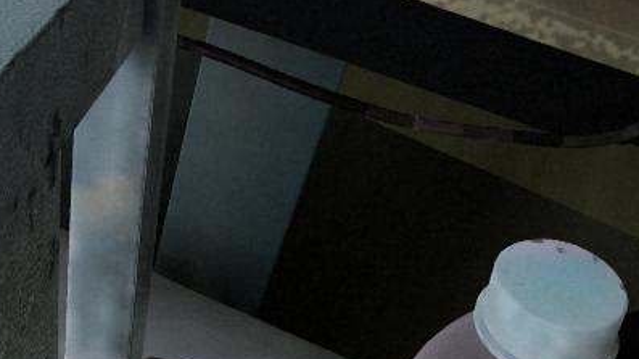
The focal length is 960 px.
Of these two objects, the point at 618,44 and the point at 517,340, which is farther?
the point at 618,44

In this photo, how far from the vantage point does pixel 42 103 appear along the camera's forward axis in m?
0.26

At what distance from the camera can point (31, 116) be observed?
0.841ft

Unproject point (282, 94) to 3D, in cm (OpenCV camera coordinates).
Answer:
(-3.2, -7.5, 85.7)

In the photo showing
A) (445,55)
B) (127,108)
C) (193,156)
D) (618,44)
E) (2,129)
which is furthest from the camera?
(193,156)

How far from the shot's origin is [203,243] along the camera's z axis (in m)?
1.01

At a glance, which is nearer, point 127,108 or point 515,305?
point 515,305

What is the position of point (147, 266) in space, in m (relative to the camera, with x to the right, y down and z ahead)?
(-0.076, 0.039, 0.433)

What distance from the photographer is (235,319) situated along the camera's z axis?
791 millimetres

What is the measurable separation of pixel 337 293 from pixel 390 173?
1.014 feet

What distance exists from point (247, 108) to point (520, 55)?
282 millimetres

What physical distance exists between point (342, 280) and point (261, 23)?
2.723ft

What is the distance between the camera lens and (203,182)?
3.108ft

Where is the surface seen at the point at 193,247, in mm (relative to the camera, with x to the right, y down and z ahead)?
(-130, 71, 1012)

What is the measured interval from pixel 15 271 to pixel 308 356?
19.80 inches

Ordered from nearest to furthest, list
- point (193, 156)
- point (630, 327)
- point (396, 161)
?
point (630, 327) < point (193, 156) < point (396, 161)

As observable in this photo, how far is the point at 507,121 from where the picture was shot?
6.207 ft

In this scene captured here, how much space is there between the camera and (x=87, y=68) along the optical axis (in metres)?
0.29

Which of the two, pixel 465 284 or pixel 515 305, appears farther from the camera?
pixel 465 284

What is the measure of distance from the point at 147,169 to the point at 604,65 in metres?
0.41

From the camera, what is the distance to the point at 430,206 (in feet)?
5.46

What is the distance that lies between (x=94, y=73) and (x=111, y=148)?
0.268ft

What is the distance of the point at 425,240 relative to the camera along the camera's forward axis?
1.60 metres
